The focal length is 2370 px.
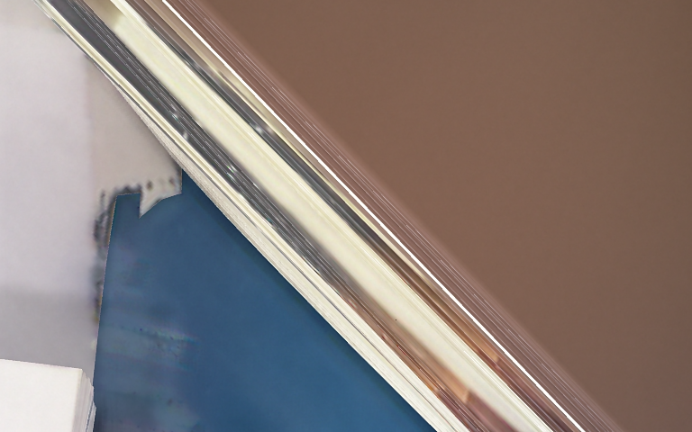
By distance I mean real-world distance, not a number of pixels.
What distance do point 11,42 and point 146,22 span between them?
0.795ft

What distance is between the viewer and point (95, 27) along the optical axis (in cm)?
137.9

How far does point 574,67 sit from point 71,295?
0.450m

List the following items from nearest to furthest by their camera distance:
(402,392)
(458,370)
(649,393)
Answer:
(649,393)
(458,370)
(402,392)

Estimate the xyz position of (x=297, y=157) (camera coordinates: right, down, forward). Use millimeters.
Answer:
(-25, -31, 1253)

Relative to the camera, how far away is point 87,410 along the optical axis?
140.1cm

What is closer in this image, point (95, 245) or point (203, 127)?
point (203, 127)

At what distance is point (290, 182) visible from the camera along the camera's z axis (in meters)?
1.319

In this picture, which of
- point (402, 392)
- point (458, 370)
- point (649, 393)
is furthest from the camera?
point (402, 392)

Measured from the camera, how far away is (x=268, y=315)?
1.485 meters

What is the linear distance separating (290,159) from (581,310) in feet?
0.710

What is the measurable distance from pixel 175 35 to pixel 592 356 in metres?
0.301

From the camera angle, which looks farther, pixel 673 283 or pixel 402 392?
pixel 402 392

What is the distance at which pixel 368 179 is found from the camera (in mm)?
1141

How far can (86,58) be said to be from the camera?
151.6 centimetres

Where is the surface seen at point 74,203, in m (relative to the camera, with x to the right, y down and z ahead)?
(-0.171, -0.008, 1.496)

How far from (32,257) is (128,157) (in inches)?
3.46

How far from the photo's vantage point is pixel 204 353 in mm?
1479

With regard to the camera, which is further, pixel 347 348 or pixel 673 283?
pixel 347 348

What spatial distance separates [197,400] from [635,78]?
17.08 inches

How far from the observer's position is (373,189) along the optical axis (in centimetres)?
115.0

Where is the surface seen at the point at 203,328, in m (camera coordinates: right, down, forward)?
(-0.089, 0.071, 1.482)

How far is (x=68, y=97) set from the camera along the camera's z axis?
1.511m
